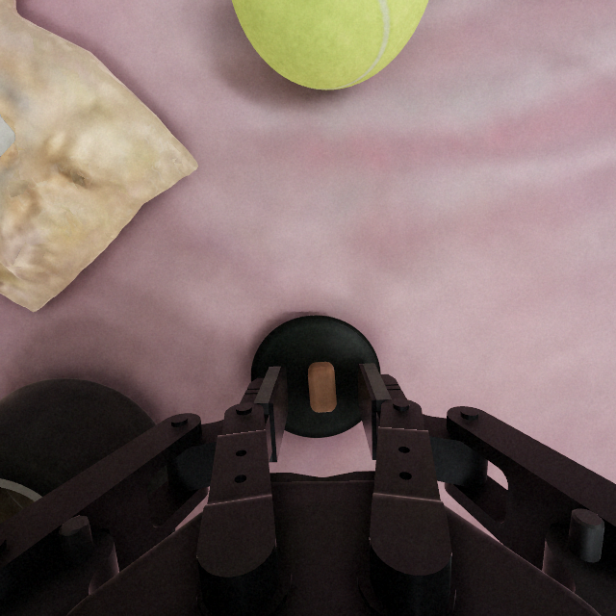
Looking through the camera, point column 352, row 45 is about 10.7 centimetres away.
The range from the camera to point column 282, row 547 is 6.5 centimetres.
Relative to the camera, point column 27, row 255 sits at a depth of 14.9 centimetres.
